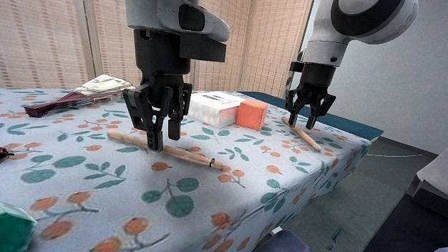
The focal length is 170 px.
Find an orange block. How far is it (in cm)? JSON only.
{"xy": [252, 120], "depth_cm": 48.2}
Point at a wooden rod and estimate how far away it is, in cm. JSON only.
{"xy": [170, 152], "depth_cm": 30.0}
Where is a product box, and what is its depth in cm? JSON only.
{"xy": [227, 117], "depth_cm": 48.3}
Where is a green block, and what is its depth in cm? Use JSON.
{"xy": [11, 240], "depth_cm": 13.5}
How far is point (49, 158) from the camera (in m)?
0.26
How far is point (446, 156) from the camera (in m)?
0.30
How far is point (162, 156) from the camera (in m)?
0.30
